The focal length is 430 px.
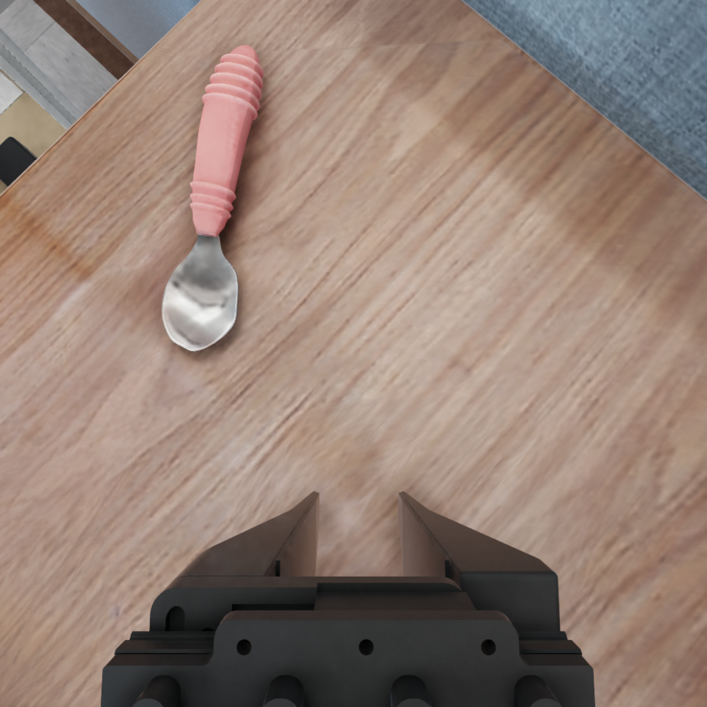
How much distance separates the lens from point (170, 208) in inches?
7.55

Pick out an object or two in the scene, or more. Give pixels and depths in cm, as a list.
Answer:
- spoon (209, 313): 18.5 cm

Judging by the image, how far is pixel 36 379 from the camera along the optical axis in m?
0.184

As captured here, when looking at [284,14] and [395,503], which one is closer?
[395,503]

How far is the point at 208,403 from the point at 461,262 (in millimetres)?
125

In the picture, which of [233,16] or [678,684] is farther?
[233,16]

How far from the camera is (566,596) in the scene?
0.581ft

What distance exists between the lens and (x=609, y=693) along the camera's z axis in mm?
174

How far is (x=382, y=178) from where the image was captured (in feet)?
0.635

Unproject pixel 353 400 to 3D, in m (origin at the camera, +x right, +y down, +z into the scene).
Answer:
(0.000, 0.020, 0.184)

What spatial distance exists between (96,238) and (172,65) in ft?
0.286

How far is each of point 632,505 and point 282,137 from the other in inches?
8.65

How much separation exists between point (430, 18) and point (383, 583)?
0.234 meters

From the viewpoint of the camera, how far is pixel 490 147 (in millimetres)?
195

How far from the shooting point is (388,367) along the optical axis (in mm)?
186

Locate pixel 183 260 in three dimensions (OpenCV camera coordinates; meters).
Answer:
(-0.073, -0.040, 0.186)

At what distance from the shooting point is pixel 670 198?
0.194 m
